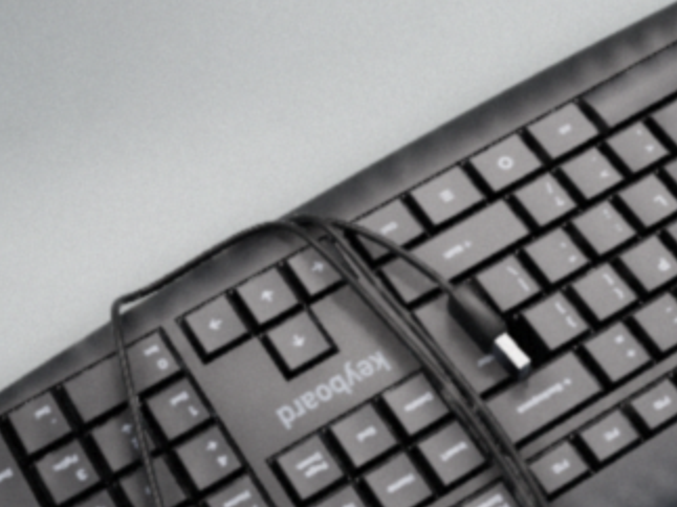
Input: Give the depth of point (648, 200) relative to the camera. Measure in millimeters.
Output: 490
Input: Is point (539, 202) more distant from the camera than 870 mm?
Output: No.
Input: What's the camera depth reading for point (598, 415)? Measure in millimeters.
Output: 456
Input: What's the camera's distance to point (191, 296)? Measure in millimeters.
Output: 481
